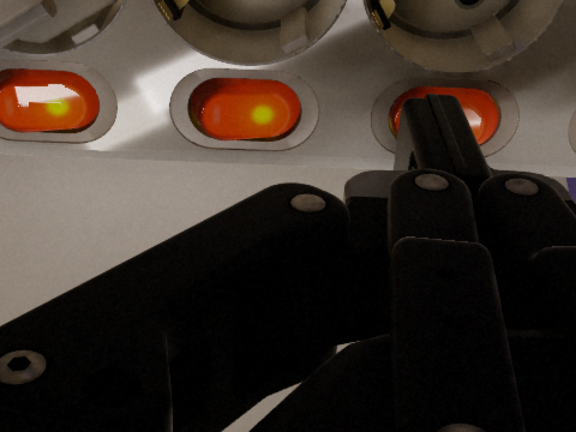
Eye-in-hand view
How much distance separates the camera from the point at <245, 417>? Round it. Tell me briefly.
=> Estimated at 28 centimeters.
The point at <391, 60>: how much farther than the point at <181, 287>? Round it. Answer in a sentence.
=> The point at <391, 60> is 7 centimeters farther back.
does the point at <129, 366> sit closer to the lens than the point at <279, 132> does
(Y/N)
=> Y
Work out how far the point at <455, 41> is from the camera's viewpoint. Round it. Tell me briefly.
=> 19 centimeters or so.
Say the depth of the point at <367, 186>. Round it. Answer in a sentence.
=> It's roughly 14 centimeters from the lens.
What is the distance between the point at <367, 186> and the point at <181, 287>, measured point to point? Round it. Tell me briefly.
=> roughly 5 centimeters
